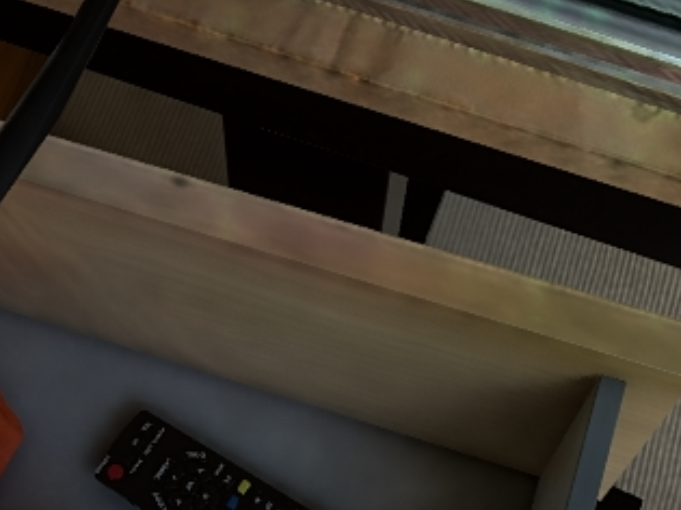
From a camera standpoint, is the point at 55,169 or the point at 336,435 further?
the point at 336,435

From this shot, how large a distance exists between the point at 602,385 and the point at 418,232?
0.667 m

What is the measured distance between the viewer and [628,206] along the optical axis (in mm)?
657

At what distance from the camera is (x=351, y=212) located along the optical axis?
78.3 cm

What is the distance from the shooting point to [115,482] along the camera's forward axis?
718mm

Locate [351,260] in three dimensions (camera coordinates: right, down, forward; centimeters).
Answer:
(0.5, 0.3, 60.5)

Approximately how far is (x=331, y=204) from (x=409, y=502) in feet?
0.579

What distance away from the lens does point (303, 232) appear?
0.608m

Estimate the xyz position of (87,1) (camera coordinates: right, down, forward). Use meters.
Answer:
(-0.032, -0.032, 0.171)

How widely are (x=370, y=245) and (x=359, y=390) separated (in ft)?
0.453

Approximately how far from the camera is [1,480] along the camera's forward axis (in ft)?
2.416

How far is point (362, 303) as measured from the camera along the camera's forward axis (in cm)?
62.4

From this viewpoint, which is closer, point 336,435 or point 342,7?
point 342,7

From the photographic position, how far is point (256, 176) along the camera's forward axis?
78.6 centimetres

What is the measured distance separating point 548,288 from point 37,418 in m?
0.315

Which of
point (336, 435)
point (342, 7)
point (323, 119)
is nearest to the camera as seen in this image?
point (342, 7)

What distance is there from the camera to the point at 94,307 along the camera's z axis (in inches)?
28.98

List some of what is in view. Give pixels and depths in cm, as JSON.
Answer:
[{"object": "black remote control", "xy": [145, 459], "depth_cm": 72.4}]
